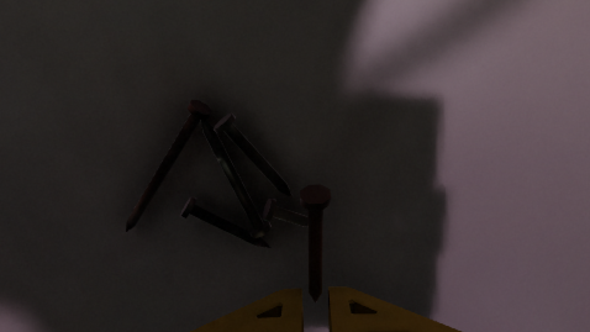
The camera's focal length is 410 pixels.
1. What's the z-distance of the nail at [264, 167] from the camera in m?
Roughly 0.103 m.
2. Gripper needs to face the nail at [264, 167]. What's the shift across and up/down in m?
0.012 m to the left / 0.021 m up.
